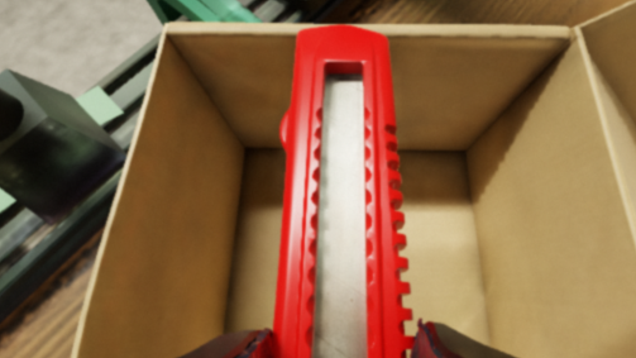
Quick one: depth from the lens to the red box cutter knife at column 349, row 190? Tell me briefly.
Looks like 8 cm.

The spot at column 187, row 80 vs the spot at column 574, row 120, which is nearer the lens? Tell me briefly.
The spot at column 574, row 120, I think.

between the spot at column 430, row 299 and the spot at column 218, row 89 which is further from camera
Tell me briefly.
That's the spot at column 430, row 299.

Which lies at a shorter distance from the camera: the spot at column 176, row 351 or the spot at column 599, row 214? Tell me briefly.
The spot at column 599, row 214 is nearer.

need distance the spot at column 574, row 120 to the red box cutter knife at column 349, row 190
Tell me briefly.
My estimate is 9 cm.

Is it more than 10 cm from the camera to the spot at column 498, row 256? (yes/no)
Yes

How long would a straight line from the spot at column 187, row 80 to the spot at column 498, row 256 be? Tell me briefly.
Somewhere around 15 cm.

